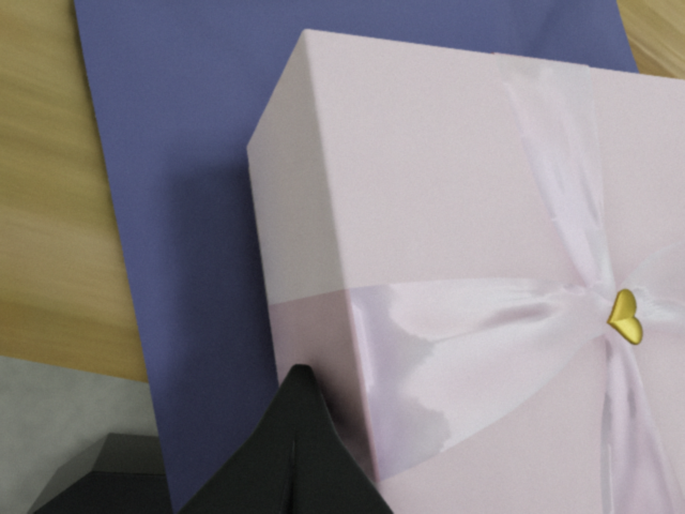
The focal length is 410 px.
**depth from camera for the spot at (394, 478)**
I'd estimate 3.2 in.

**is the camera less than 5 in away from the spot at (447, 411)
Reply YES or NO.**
YES

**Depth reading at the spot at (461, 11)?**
The spot at (461, 11) sits about 8.6 in away.

